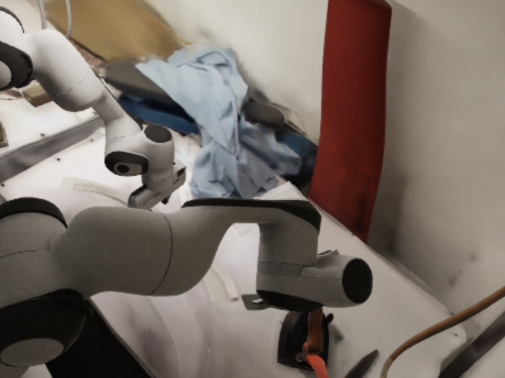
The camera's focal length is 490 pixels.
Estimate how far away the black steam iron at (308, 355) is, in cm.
129.7
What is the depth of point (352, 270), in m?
0.76
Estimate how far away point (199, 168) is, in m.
1.63
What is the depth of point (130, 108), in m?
1.75
